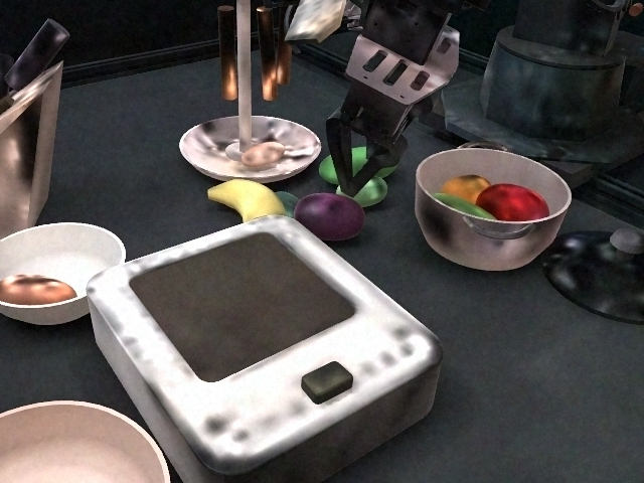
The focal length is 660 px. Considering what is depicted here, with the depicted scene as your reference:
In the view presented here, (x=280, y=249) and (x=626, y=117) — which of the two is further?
(x=626, y=117)

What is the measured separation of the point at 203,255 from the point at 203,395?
129mm

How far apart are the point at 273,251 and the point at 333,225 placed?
0.269 feet

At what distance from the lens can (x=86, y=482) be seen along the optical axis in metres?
0.34

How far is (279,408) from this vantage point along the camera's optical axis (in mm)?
339

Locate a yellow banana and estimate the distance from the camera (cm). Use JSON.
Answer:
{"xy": [248, 198], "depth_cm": 54.1}

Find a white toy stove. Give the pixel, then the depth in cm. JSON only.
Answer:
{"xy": [247, 379], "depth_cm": 35.4}

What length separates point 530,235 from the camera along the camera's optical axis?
1.617 feet

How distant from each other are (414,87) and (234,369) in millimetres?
218

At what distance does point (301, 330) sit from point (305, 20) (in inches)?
6.98

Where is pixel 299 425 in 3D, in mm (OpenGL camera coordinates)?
(-11, -91, -330)

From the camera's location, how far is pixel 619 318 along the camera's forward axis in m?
0.48

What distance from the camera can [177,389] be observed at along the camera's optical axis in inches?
13.60

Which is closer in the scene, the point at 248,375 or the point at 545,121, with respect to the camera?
the point at 248,375

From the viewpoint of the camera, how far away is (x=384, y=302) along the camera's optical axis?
1.355 feet

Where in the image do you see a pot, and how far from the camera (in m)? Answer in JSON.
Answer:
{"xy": [495, 252], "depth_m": 0.500}

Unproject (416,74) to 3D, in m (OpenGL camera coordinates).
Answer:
(0.059, 0.105, -0.419)

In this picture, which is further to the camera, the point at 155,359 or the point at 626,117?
the point at 626,117

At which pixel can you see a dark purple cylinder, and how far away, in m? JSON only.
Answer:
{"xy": [46, 47], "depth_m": 0.494}

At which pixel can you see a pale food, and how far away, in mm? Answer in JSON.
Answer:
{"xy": [264, 154], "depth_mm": 633}

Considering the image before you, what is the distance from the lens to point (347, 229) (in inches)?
20.75

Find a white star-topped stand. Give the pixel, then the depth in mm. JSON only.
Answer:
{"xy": [279, 76], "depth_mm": 637}

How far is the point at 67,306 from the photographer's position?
0.42 meters
